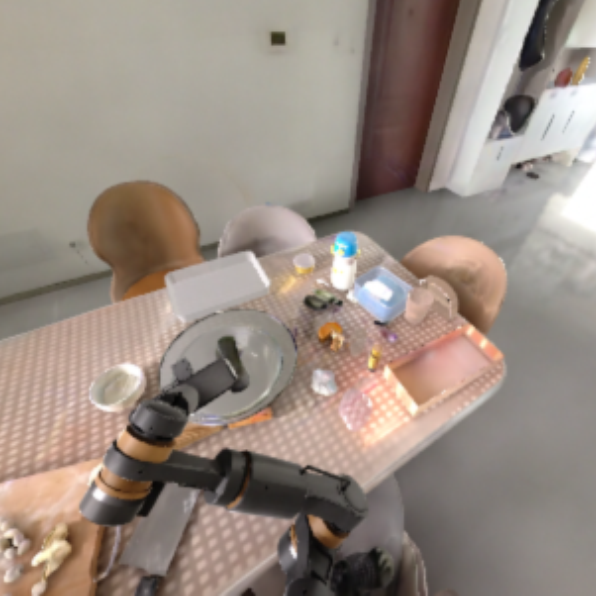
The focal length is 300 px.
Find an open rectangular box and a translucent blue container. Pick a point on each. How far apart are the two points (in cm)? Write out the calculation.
Open rectangular box: at (450, 357), depth ~ 84.7 cm
Translucent blue container: at (383, 292), depth ~ 91.0 cm
Difference across the image ~ 25.6 cm
Depth difference = 91.0 - 84.7 = 6.3 cm
Straight-line distance = sqrt(difference across the image**2 + depth difference**2) = sqrt(25.6**2 + 6.3**2) = 26.4 cm
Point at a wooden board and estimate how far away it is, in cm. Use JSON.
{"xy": [40, 494], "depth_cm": 56.7}
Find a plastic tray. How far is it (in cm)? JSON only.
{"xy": [224, 288], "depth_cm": 100.9}
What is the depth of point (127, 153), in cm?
170.4
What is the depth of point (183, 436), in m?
0.63
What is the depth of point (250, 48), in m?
1.69
